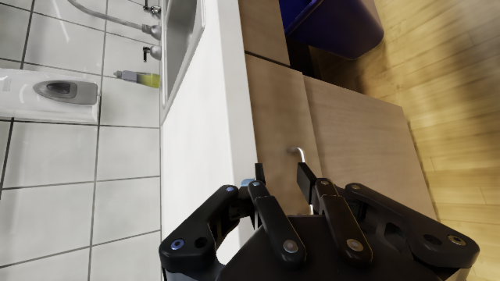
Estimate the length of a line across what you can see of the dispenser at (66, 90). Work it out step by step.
Real size ≈ 7.1 cm
Edges: (65, 102), (67, 80)
Apparent size = √((67 - 65)² + (102 - 80)²) = 22 px
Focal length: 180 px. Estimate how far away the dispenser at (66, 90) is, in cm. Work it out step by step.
Distance = focal length · real size / apparent size = 180 · 7.1 / 22 = 58.1 cm
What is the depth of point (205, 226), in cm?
8.6
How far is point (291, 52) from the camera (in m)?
1.051
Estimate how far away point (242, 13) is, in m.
0.321
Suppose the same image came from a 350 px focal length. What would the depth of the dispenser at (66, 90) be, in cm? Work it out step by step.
Distance = focal length · real size / apparent size = 350 · 7.1 / 22 = 113.0 cm
